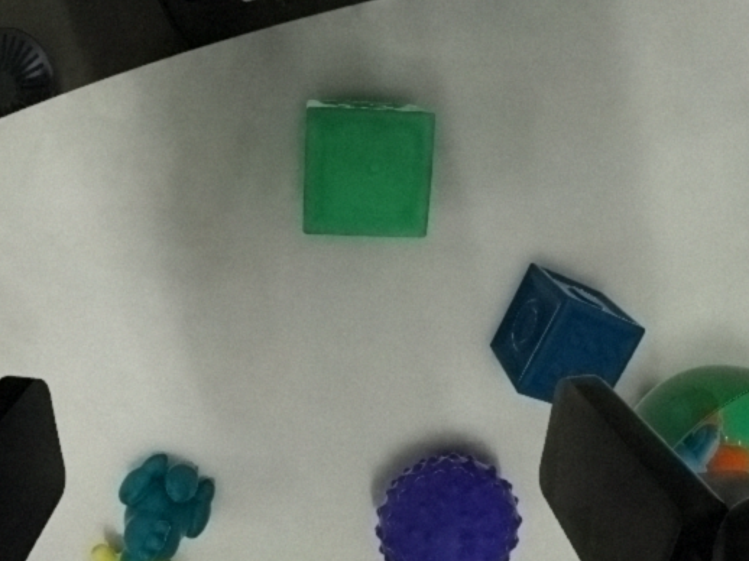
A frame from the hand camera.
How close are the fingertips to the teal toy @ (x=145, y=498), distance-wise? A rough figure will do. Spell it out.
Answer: twenty-seven centimetres
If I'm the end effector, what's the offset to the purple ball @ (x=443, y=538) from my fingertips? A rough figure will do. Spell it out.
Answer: seven centimetres to the right / seventeen centimetres down / fourteen centimetres forward
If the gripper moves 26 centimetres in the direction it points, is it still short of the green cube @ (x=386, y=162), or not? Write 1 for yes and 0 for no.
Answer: 0
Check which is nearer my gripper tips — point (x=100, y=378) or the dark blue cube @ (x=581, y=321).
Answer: the dark blue cube @ (x=581, y=321)
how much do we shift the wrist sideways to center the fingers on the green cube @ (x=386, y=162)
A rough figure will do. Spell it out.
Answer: four centimetres to the right
